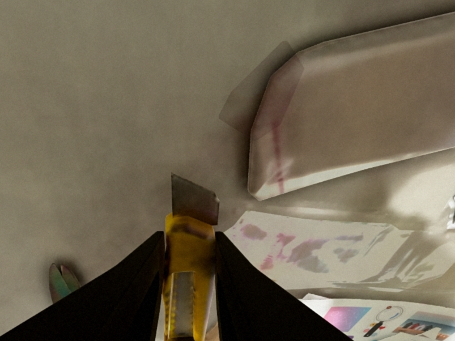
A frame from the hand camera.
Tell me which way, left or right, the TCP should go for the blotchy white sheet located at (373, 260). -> Right
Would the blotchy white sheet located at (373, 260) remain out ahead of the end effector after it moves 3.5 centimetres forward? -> Yep
